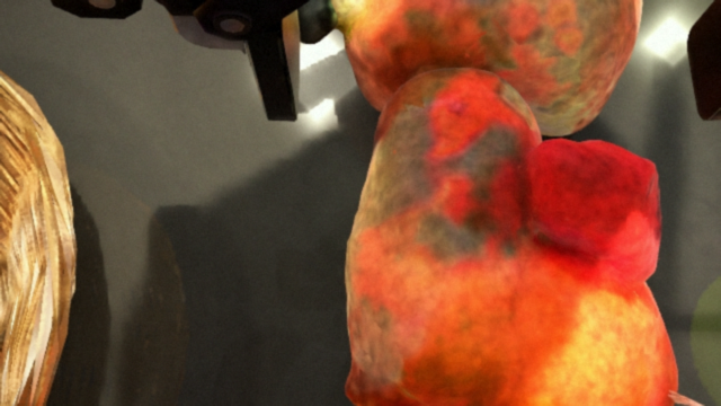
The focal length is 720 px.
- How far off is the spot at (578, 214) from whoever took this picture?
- 16.6 centimetres
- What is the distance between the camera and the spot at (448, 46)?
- 20.3 centimetres
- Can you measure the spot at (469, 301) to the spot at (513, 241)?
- 1.9 centimetres
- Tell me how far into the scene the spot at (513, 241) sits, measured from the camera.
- 17.0 centimetres
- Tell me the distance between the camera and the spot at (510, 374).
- 16.6 centimetres
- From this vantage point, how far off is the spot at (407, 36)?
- 20.3 centimetres
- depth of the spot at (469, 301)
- 16.2 centimetres
